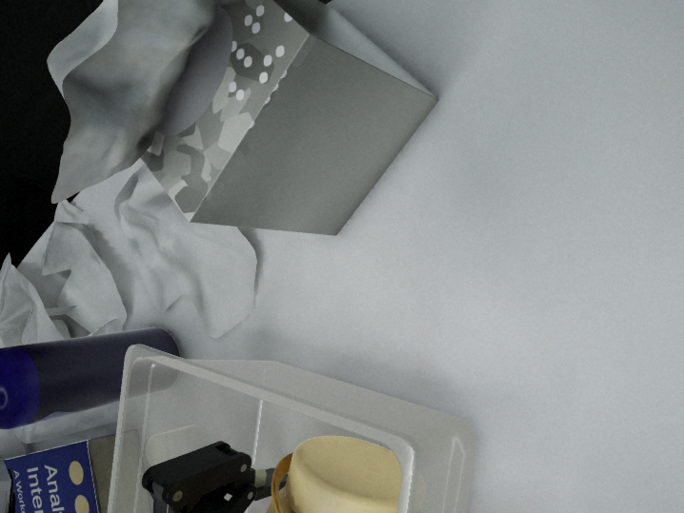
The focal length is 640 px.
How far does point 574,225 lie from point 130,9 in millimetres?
240

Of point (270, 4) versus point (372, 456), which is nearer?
point (270, 4)

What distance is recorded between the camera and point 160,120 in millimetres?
334

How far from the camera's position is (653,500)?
31.6 centimetres

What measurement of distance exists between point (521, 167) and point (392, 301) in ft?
0.371

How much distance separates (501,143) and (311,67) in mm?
127

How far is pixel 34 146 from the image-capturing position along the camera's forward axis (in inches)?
76.84

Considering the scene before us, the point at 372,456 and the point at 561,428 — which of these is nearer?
the point at 561,428

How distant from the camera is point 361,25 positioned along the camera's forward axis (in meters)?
0.422

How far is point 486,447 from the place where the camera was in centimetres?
36.6

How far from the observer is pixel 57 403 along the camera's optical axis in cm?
41.8

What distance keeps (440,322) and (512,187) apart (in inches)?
3.51

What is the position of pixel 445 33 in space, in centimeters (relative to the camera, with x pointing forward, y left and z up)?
(38.7, -6.2, 13.4)

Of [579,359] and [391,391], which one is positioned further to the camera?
[391,391]

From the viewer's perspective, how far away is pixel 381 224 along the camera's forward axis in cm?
40.9

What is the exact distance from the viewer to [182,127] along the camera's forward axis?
1.070ft

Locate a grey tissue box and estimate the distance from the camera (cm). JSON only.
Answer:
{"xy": [271, 94], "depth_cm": 29.4}

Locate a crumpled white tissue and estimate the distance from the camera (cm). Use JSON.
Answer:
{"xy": [30, 325], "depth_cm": 59.6}

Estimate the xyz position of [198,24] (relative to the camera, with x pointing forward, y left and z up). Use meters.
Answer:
(0.300, 0.067, 0.108)
